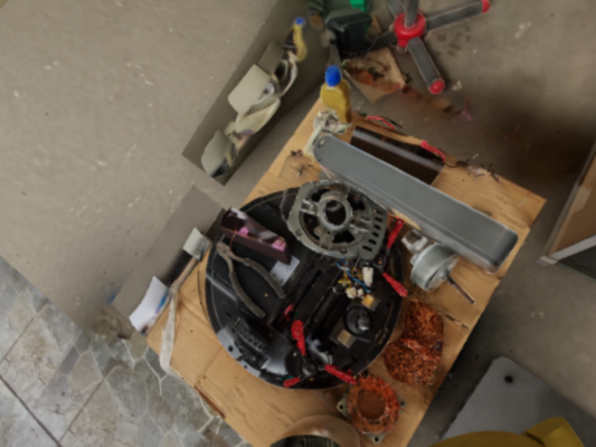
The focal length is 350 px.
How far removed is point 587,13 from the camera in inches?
47.78

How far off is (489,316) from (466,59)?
2.810 feet

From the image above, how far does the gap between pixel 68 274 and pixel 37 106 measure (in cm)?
84.5

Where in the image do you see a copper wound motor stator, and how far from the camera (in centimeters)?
(391, 398), 51.9 centimeters

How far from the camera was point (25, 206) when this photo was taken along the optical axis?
1.36 metres

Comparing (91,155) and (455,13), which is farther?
(91,155)

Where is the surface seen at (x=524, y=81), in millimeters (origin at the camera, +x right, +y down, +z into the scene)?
(732, -462, 1175)

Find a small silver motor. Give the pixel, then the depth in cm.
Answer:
(425, 256), 54.6 cm

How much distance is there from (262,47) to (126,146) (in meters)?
0.66

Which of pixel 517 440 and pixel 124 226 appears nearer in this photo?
pixel 517 440

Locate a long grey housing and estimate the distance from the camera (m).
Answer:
[491, 254], 0.464 m

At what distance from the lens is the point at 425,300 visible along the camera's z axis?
0.60 m

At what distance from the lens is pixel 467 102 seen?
118.5 cm

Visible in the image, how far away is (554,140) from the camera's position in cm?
110.0

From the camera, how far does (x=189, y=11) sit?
1.54 meters

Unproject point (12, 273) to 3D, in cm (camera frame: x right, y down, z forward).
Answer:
(-116.4, 20.3, 136.9)

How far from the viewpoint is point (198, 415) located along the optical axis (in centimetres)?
101.5

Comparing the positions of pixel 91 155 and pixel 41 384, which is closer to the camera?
pixel 41 384

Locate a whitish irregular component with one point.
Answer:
(323,121)

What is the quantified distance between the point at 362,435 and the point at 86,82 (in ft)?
5.64

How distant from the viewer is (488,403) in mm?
894

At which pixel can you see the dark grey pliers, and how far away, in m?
(221, 251), 0.593 m
